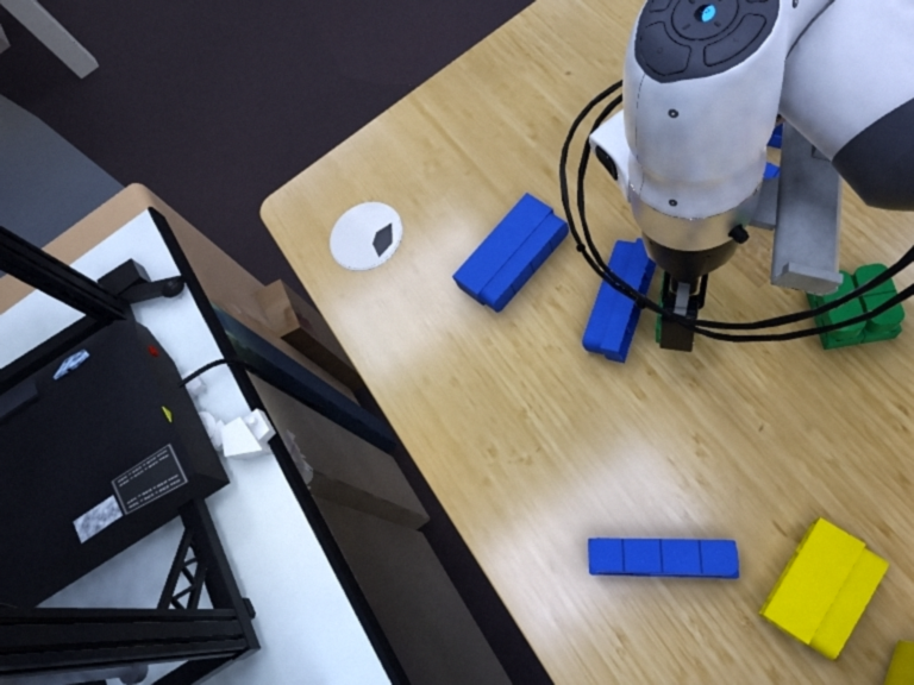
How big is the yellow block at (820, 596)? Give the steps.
Actual size ≈ 9.7 cm
Opposite edges: (795, 639), (855, 537)
Size in the image = √((855 - 795)² + (639 - 537)²) = 118 px
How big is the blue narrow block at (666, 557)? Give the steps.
Actual size ≈ 12.3 cm
Opposite edges: (588, 555), (737, 559)
Size in the image = √((737 - 588)² + (559 - 555)²) = 149 px
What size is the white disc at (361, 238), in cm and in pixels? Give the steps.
Actual size ≈ 8.8 cm
Opposite edges: (339, 261), (391, 210)
Size in the image = √((391 - 339)² + (261 - 210)²) = 73 px
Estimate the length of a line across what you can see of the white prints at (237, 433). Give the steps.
Actual size ≈ 4.3 cm
Opposite edges: (237, 418), (239, 460)
Size in the image = √((239 - 237)² + (460 - 418)²) = 42 px
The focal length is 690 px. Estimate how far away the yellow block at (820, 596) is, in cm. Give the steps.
Distance from the camera = focal length × actual size / size in the image = 690 × 9.7 / 118 = 56.7 cm
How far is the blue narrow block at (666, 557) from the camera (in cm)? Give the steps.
Distance from the camera = focal length × actual size / size in the image = 690 × 12.3 / 149 = 57.0 cm
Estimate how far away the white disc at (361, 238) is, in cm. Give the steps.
Distance from the camera = focal length × actual size / size in the image = 690 × 8.8 / 73 = 83.2 cm
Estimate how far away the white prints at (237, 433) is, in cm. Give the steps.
Distance from the camera = focal length × actual size / size in the image = 690 × 4.3 / 42 = 70.6 cm
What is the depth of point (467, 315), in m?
0.763
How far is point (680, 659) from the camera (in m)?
0.594
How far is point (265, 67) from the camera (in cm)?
212.0
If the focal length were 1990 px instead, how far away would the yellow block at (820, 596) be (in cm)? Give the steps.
Distance from the camera = focal length × actual size / size in the image = 1990 × 9.7 / 118 = 163.6 cm
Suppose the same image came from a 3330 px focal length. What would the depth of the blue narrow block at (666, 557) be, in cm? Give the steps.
Distance from the camera = focal length × actual size / size in the image = 3330 × 12.3 / 149 = 274.9 cm
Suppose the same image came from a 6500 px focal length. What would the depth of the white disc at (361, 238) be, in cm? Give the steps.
Distance from the camera = focal length × actual size / size in the image = 6500 × 8.8 / 73 = 783.6 cm
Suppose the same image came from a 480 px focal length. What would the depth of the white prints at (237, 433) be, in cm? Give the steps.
Distance from the camera = focal length × actual size / size in the image = 480 × 4.3 / 42 = 49.1 cm
